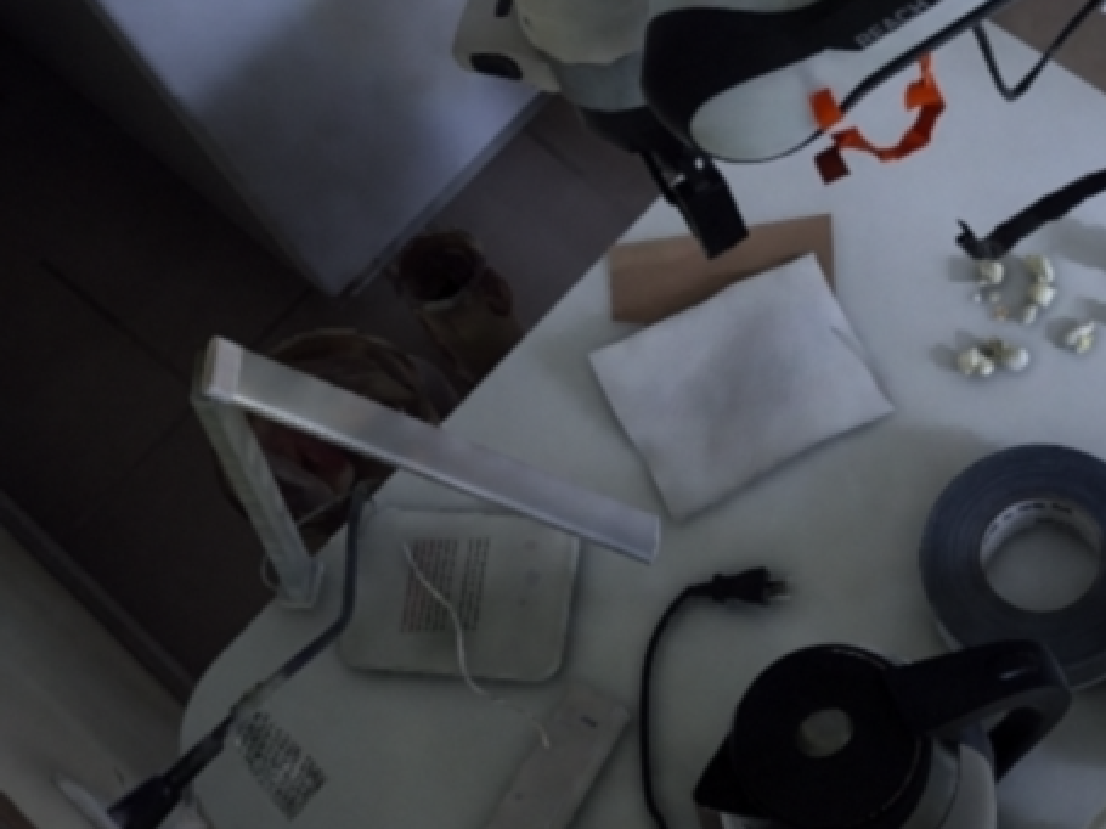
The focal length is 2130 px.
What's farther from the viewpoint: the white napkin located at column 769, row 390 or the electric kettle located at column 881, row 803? The white napkin
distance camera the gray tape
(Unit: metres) 1.33 m
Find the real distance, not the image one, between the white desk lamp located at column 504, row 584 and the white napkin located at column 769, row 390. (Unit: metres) 0.22 m
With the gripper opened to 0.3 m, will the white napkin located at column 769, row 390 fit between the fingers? Yes
